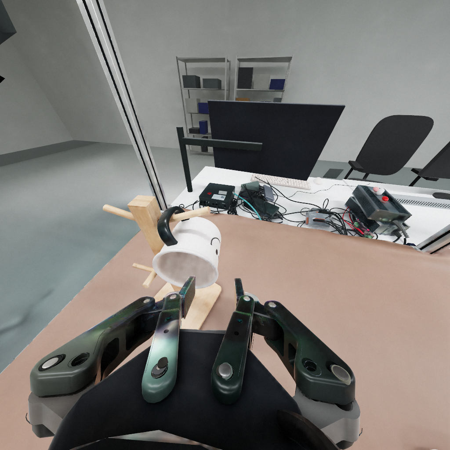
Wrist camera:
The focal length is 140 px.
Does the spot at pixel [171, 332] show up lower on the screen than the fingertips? Yes.
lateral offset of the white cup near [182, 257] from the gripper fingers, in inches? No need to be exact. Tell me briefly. For the white cup near [182, 257]: 3 inches to the left.
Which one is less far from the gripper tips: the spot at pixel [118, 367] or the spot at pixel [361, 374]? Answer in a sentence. The spot at pixel [118, 367] is closer.
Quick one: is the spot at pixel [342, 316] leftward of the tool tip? No.
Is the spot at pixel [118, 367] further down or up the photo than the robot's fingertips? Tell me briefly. The spot at pixel [118, 367] is further down in the photo.
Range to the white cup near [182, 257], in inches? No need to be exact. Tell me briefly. 10 inches from the camera.
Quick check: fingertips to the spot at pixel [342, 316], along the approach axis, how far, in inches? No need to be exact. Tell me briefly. Approximately 9 inches.
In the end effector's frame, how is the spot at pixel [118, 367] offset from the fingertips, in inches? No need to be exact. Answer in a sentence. The TCP reaches the spot at pixel [118, 367] after a tool-frame translation of 9 inches to the left, 10 inches down and 5 inches forward.
